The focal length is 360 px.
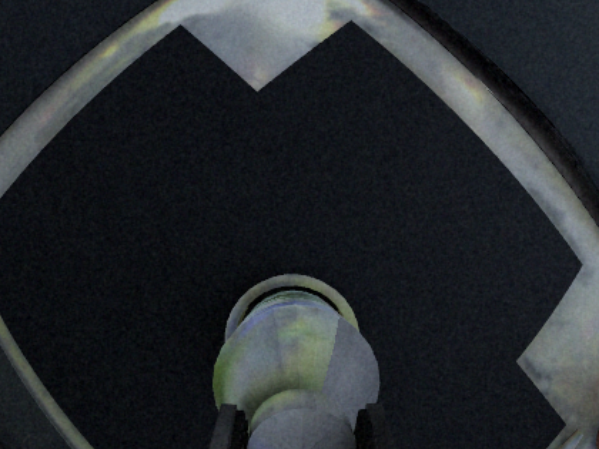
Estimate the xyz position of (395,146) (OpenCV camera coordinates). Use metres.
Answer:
(0.087, -0.069, 0.309)

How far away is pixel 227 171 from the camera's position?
30.4cm

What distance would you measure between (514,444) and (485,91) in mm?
368

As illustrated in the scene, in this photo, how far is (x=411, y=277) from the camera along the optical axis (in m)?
0.296

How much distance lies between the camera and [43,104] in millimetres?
311

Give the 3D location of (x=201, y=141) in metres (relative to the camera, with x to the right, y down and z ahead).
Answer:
(-0.087, -0.073, 0.306)

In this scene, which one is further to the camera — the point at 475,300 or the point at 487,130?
the point at 487,130

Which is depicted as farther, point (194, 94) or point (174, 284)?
point (194, 94)

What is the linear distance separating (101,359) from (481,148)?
0.408 m

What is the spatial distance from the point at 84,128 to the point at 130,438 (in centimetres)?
30.5

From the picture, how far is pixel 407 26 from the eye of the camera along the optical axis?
1.076 ft

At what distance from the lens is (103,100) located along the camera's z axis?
1.017 ft

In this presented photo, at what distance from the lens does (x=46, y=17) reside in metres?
0.319

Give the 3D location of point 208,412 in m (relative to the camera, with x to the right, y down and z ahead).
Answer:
(-0.077, 0.166, 0.279)

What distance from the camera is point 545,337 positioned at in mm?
293

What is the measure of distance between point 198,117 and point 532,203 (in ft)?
1.096

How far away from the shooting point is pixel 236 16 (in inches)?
12.82

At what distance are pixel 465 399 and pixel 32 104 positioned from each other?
0.543 metres

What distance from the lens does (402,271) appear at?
0.973 feet

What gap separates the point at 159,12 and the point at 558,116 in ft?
1.466
